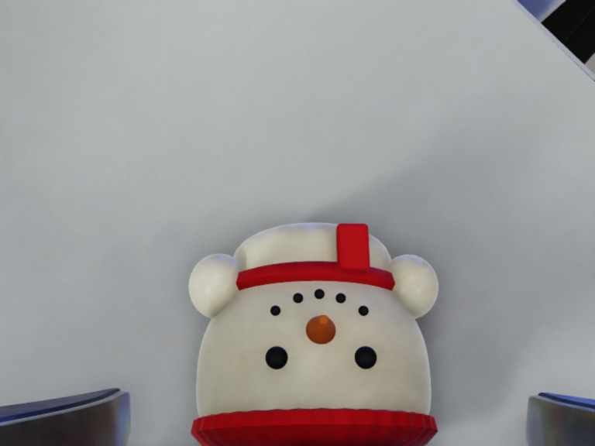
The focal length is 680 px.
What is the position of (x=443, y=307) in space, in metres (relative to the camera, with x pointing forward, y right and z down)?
(0.176, 0.038, 0.022)

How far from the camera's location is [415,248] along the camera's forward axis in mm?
176

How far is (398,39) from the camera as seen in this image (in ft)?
0.588

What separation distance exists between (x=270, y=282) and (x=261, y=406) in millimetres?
25

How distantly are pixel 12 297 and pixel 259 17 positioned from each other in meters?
0.096

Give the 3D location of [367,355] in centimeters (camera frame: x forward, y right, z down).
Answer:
(12.4, 1.3, 2.4)

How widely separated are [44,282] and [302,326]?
8.0 cm

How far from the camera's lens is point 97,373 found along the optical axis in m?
0.172

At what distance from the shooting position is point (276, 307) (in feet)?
0.425

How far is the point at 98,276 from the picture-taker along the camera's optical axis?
6.83 inches

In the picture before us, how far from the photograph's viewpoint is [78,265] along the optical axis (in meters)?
0.173

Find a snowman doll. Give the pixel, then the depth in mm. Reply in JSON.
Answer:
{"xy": [279, 326], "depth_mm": 128}

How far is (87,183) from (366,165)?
7.2 centimetres

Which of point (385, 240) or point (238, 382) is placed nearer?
point (238, 382)

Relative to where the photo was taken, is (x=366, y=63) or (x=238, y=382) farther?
(x=366, y=63)

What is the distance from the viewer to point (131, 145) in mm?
176

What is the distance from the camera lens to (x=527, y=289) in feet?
0.580

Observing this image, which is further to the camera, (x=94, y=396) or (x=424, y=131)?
(x=424, y=131)
